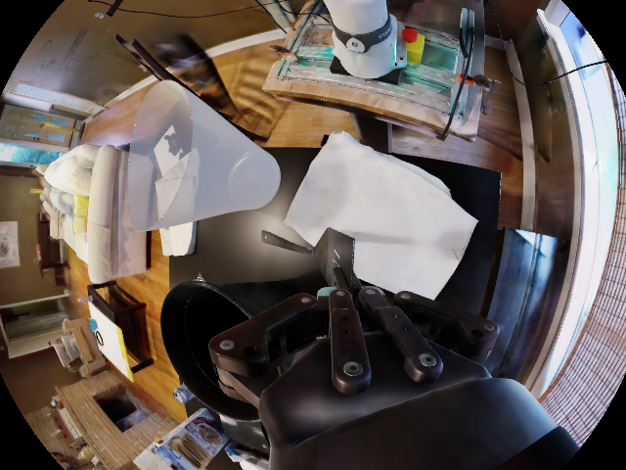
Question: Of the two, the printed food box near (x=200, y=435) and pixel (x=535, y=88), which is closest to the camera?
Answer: The printed food box near (x=200, y=435).

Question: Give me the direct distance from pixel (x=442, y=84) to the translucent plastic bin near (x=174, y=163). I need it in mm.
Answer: 644 mm.

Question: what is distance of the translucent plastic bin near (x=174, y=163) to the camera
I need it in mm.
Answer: 437 mm.

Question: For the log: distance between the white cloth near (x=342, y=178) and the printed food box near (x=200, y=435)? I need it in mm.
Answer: 1053 mm.

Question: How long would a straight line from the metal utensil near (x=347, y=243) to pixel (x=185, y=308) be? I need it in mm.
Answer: 410 mm.

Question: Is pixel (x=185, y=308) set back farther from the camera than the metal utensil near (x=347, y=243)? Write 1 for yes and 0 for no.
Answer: 1

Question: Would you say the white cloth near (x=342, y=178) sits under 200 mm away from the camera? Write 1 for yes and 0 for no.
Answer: 0

